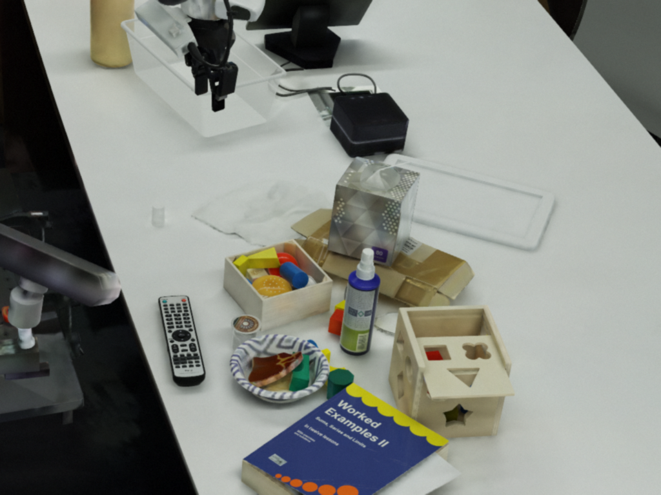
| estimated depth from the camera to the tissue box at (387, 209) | 2.32 m |
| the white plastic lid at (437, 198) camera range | 2.66 m |
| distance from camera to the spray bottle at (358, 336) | 2.24 m |
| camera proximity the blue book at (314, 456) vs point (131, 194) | The blue book at (314, 456) |
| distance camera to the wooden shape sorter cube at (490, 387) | 2.03 m |
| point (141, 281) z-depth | 2.37 m |
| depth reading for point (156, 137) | 2.76 m |
